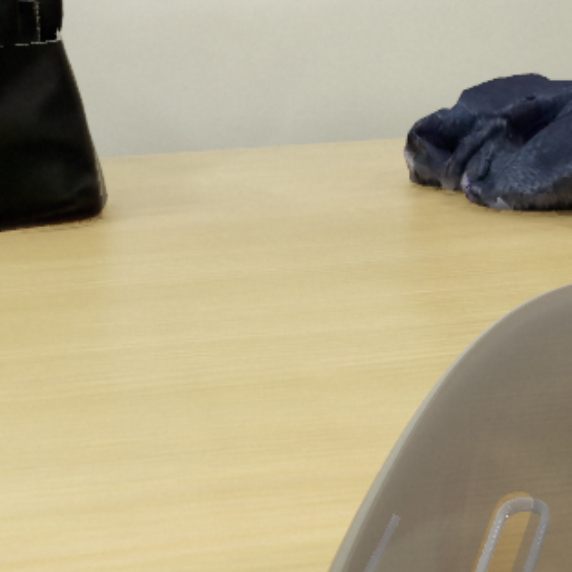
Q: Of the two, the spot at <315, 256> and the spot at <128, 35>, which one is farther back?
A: the spot at <128, 35>
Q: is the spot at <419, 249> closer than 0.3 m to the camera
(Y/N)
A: N
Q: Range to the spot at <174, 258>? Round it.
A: 0.57 m
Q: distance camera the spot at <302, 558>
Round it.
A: 0.28 m
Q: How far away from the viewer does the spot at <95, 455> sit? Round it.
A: 0.34 m
